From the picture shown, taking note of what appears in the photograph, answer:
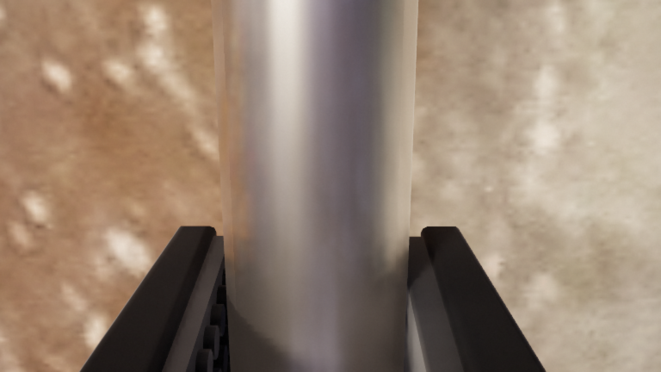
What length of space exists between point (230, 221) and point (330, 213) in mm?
11

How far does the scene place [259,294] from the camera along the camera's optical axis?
65 mm

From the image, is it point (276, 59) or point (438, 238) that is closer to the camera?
point (276, 59)

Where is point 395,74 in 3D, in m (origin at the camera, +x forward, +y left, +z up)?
(0.060, -0.006, 0.010)

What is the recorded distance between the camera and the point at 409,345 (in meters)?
0.070

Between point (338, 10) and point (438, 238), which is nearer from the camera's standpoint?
point (338, 10)

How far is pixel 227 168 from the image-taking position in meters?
0.064

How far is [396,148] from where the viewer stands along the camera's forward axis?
6.3 cm

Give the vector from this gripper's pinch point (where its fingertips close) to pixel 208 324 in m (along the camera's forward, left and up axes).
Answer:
(-0.017, 0.010, 0.002)

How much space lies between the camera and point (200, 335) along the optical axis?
0.064 meters

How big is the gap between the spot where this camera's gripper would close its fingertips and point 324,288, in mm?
23

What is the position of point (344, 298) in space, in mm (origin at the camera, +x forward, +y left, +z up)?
(64, -1, -10)

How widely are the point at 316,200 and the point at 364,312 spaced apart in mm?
12

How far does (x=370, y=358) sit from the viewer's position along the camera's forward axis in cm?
6.7

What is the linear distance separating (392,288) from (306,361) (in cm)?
1.1

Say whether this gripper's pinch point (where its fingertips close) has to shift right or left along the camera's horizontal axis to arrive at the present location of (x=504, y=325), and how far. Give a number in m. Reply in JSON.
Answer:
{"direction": "right", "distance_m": 0.017}

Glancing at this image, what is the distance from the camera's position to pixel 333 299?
64mm

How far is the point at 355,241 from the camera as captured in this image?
0.063 m

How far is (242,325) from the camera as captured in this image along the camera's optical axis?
6.8cm

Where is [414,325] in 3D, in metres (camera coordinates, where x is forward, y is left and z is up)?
(0.066, -0.008, -0.013)
